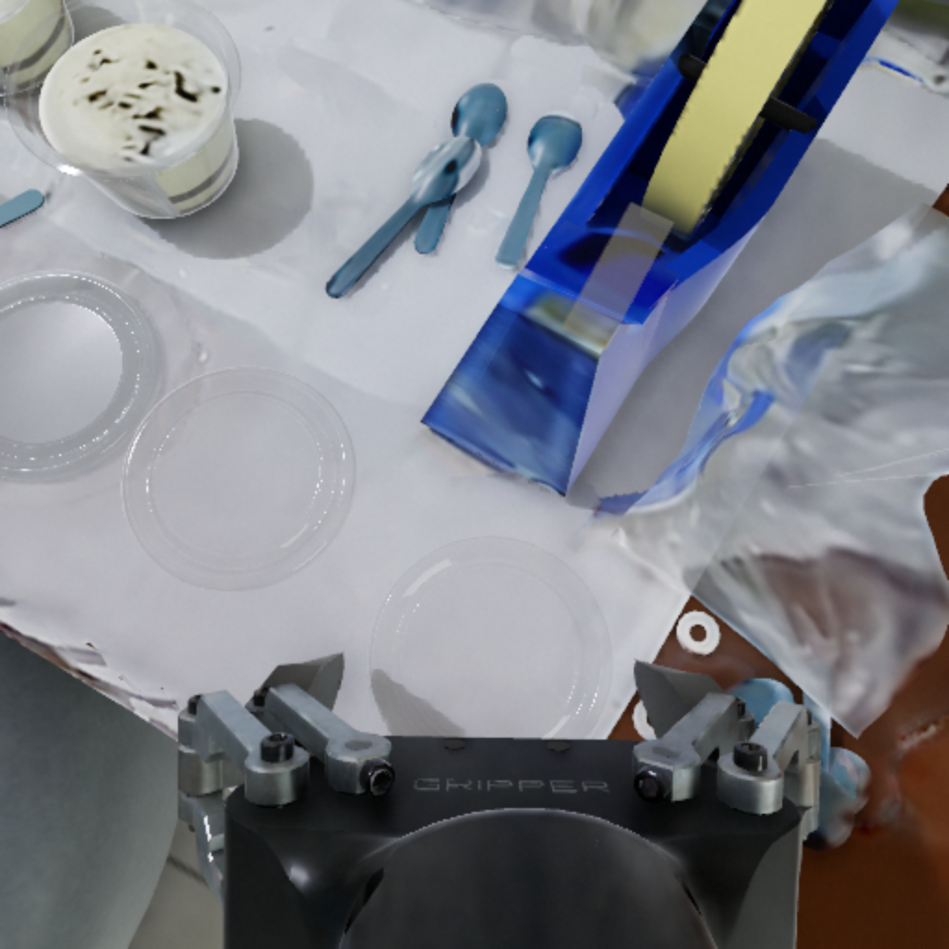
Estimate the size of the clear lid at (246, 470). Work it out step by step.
Physical size ≈ 8.0 cm
Endpoints: (154, 563), (323, 394)
Apparent size = sqrt((323 - 154)^2 + (563 - 394)^2) = 239 px
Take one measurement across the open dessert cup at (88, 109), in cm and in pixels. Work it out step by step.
Physical size ≈ 7.5 cm
Endpoints: (6, 109), (233, 109)
Apparent size = 233 - 6 = 227 px
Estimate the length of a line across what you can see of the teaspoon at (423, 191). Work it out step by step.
Physical size ≈ 8.5 cm
Endpoints: (326, 289), (476, 139)
Apparent size = sqrt((476 - 326)^2 + (289 - 139)^2) = 212 px
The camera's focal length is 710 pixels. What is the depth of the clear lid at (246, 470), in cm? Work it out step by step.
Distance = focal length * physical size / apparent size = 710 * 8.0 / 239 = 23.8 cm
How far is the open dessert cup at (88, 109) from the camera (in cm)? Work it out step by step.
Distance = focal length * physical size / apparent size = 710 * 7.5 / 227 = 23.5 cm
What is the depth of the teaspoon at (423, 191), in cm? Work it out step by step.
Distance = focal length * physical size / apparent size = 710 * 8.5 / 212 = 28.5 cm
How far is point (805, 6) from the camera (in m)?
0.17
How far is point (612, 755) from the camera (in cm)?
13.3
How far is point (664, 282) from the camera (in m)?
0.21
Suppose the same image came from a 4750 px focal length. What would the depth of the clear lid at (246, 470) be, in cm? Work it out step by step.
Distance = focal length * physical size / apparent size = 4750 * 8.0 / 239 = 159.0 cm
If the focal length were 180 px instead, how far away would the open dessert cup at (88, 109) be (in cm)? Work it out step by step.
Distance = focal length * physical size / apparent size = 180 * 7.5 / 227 = 5.9 cm
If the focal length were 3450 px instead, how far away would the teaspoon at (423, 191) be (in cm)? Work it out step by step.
Distance = focal length * physical size / apparent size = 3450 * 8.5 / 212 = 138.3 cm
